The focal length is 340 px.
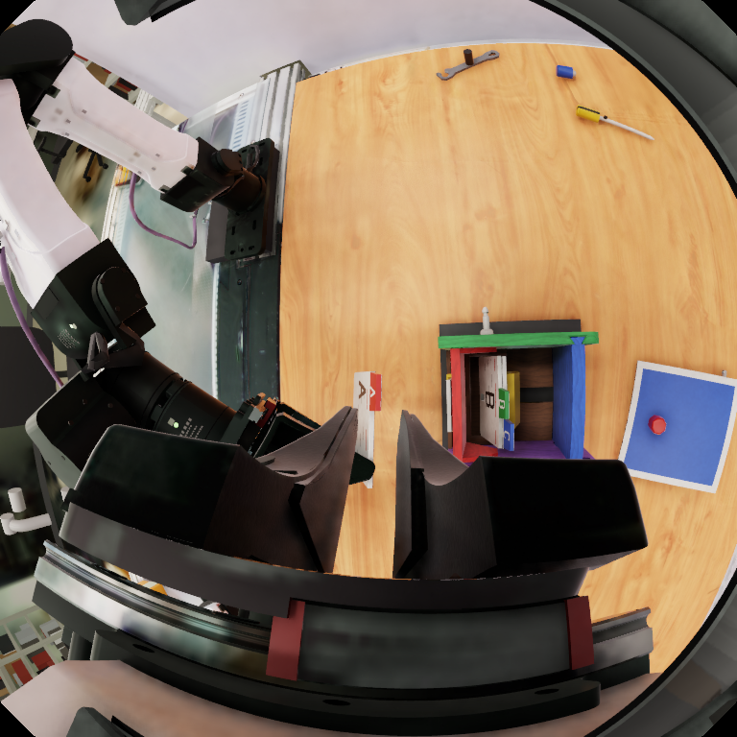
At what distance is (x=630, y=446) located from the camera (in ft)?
1.007

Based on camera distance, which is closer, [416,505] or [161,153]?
[416,505]

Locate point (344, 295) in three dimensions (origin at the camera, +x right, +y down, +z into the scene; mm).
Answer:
(-30, -94, 429)

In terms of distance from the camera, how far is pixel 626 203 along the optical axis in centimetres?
30.3

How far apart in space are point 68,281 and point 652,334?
544mm

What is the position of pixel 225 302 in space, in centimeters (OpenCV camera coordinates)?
(-22.4, -10.3, 49.7)

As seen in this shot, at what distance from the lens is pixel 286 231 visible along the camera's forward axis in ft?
1.497

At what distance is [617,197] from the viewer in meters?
0.306

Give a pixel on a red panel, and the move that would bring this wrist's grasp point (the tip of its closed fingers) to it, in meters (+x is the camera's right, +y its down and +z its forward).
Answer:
[465,453], offset (0.085, 0.060, 0.155)

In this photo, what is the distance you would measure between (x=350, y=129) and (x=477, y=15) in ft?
1.035

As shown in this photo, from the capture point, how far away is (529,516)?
0.030m

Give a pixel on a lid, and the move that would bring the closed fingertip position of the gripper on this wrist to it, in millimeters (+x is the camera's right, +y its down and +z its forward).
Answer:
(678,410), offset (346, 30, 129)

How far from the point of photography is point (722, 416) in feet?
0.770

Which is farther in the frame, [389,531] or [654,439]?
[389,531]

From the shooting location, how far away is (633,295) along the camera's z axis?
310 millimetres

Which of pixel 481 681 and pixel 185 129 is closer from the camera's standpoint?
pixel 481 681

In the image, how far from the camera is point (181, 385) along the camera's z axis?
0.741 feet

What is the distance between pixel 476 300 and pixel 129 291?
0.343 metres

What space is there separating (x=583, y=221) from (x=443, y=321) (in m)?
0.217
